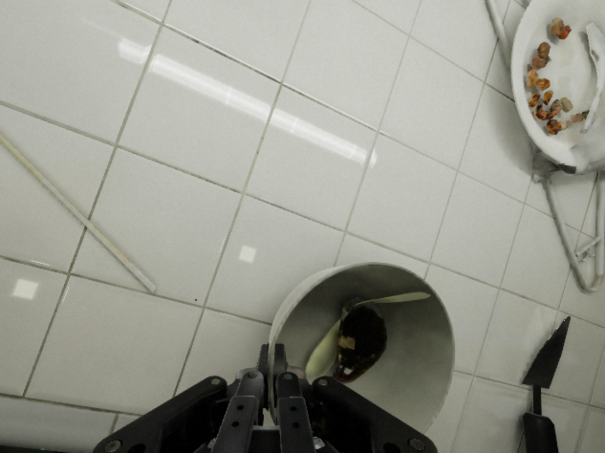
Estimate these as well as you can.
The along-axis distance from the fingertips to the spoon seen at <318, 359> works out to five centimetres.
The gap between the jaw tips and the thin stick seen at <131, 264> is about fourteen centimetres.
The in-plane displacement between the gripper axis and the spoon seen at <318, 359> amounts to four centimetres right and three centimetres down.
